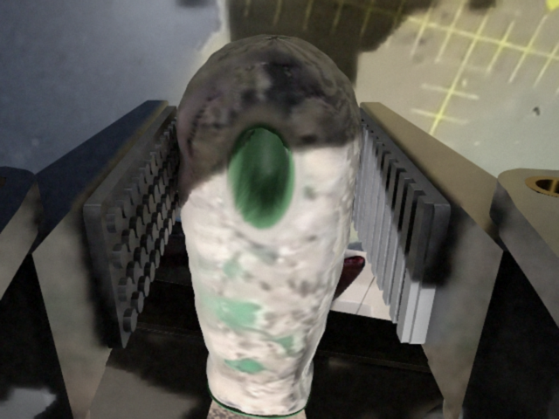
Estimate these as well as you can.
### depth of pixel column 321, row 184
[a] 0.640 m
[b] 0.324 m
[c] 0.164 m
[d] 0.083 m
[d]

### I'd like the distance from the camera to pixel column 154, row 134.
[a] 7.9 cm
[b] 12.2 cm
[a]

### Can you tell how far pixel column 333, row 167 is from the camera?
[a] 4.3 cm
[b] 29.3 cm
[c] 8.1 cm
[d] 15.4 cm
[c]

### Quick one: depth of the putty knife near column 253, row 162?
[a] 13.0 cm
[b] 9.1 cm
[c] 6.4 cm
[b]

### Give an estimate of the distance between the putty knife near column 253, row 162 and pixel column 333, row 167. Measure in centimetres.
1.8 cm

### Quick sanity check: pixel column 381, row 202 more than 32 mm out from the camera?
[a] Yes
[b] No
[a]

